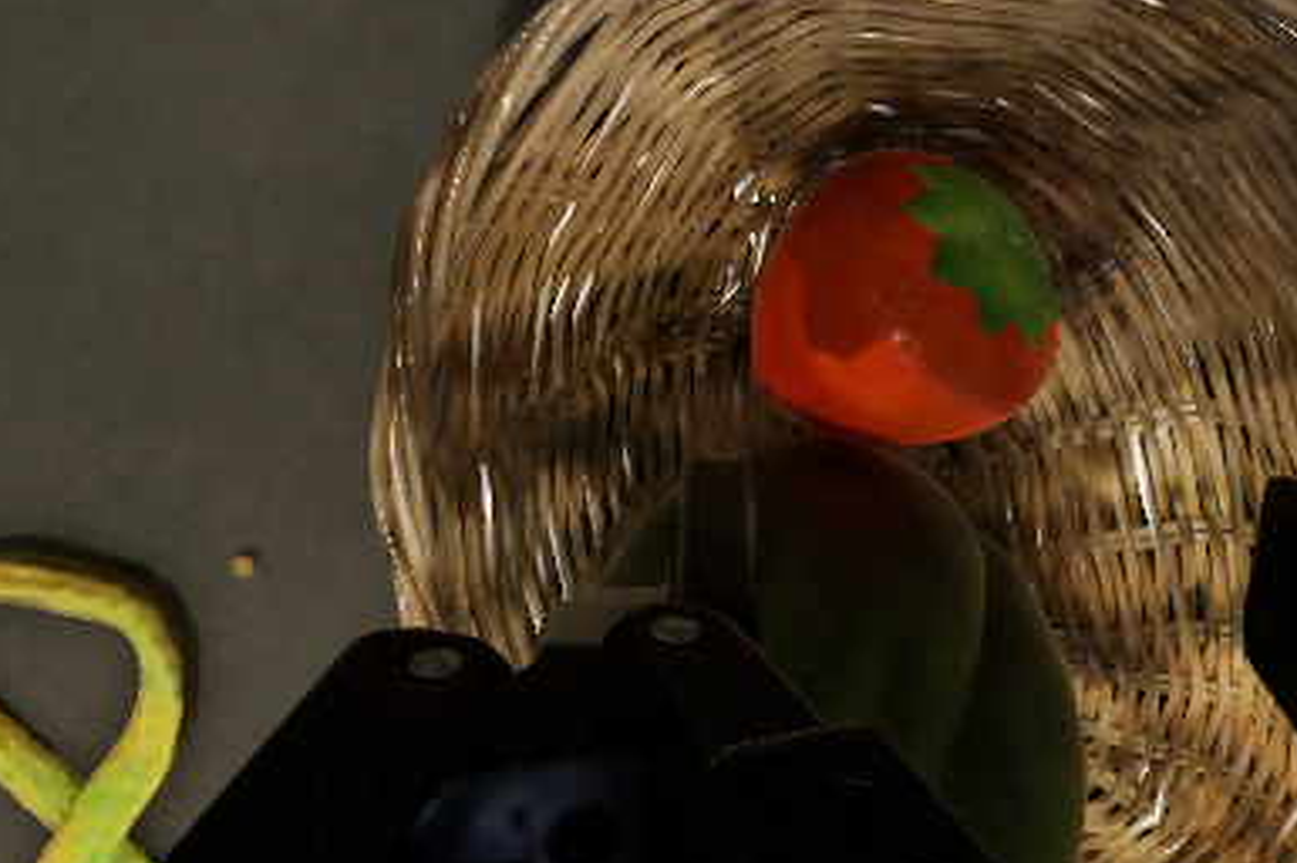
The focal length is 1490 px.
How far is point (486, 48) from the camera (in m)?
0.255
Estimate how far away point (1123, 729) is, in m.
0.264
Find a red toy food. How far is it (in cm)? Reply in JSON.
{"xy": [914, 318], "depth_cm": 20.6}
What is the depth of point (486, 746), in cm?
10.8
